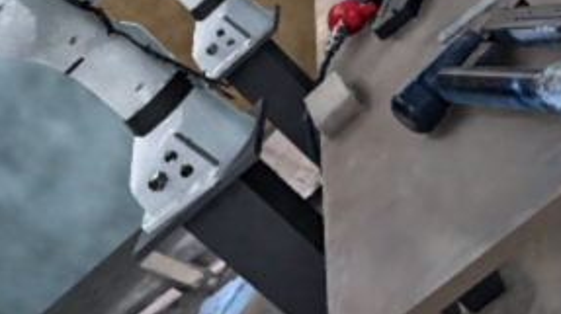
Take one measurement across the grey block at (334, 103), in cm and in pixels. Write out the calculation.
Actual size ≈ 5.7 cm
Endpoints: (314, 122), (351, 89)
Apparent size = √((351 - 314)² + (122 - 89)²) = 50 px
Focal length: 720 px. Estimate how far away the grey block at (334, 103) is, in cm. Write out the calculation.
Distance from the camera = focal length · actual size / apparent size = 720 · 5.7 / 50 = 82.1 cm
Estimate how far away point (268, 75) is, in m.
1.620
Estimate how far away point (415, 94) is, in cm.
63.2
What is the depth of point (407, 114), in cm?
63.1
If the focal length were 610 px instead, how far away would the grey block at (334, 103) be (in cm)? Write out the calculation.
Distance from the camera = focal length · actual size / apparent size = 610 · 5.7 / 50 = 69.5 cm
